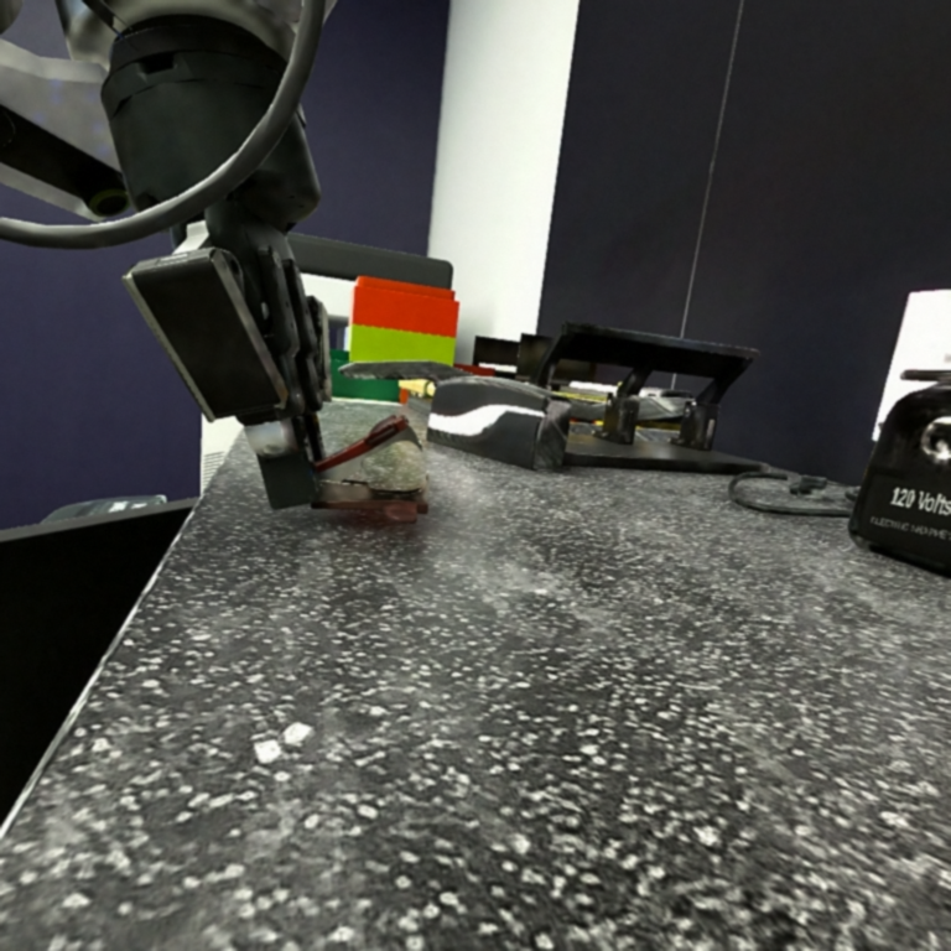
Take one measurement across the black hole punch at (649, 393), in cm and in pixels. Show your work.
Real size: about 14.0 cm
Endpoints: (644, 470), (653, 333)
Apparent size = sqrt((653 - 644)^2 + (470 - 333)^2) = 137 px
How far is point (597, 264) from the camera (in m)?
1.122
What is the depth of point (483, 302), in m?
1.778
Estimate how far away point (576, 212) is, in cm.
121.6
